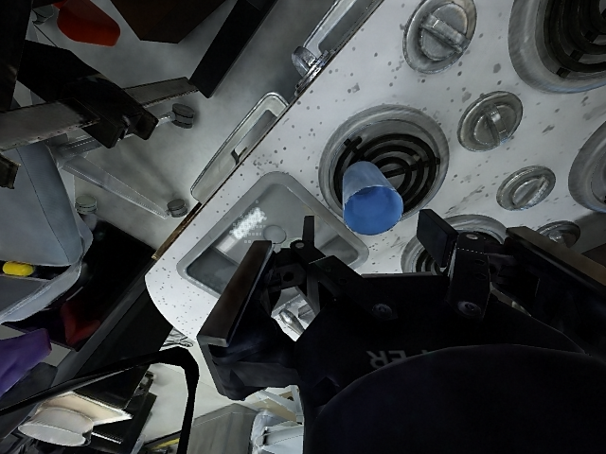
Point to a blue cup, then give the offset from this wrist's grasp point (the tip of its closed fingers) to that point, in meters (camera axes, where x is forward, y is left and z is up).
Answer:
(373, 208), offset (0.063, -0.026, 0.012)

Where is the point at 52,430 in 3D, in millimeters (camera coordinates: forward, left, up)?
(890, 934, -761)

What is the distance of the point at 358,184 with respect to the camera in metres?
0.19

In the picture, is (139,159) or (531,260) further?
(139,159)

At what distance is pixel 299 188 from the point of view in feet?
0.91

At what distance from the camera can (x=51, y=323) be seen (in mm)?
731

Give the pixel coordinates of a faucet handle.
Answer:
[289, 318]

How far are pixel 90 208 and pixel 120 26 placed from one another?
0.66 metres

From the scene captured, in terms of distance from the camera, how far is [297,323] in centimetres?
38.2

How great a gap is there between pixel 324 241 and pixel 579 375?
37.5 cm

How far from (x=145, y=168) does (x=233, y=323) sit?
3.340ft

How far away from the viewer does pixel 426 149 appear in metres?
0.23

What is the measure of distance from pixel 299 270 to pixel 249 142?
2.534 ft

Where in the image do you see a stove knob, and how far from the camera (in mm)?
(518, 196), 257 mm

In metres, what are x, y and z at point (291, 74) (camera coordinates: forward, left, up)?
(0.688, 0.034, 0.441)

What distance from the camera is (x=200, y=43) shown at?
0.66 m

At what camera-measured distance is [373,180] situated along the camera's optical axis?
190 mm

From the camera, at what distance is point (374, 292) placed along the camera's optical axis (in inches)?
3.16

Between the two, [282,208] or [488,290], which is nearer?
[488,290]

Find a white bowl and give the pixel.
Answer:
[62,424]

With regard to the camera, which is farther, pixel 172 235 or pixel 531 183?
pixel 172 235
